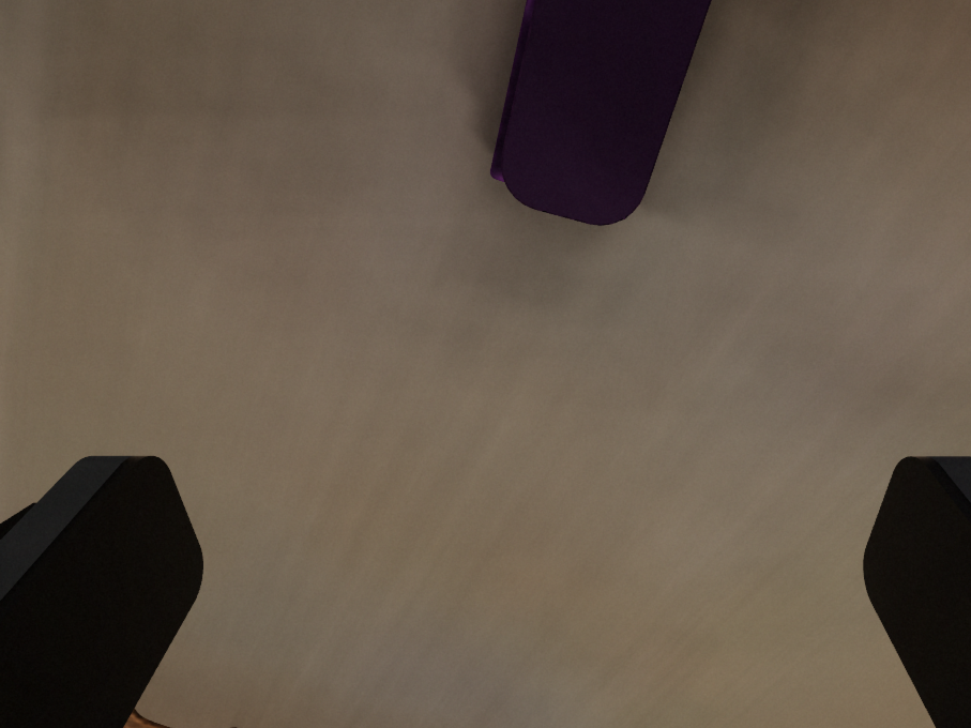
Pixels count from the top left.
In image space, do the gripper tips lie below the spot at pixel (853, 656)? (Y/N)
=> N
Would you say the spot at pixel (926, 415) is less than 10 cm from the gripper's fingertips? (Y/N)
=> N
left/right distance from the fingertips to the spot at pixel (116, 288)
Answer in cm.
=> 11.2 left
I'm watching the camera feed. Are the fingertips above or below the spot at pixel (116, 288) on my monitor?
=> below
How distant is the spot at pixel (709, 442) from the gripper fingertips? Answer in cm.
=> 12.5
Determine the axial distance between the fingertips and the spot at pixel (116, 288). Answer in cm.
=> 9.5
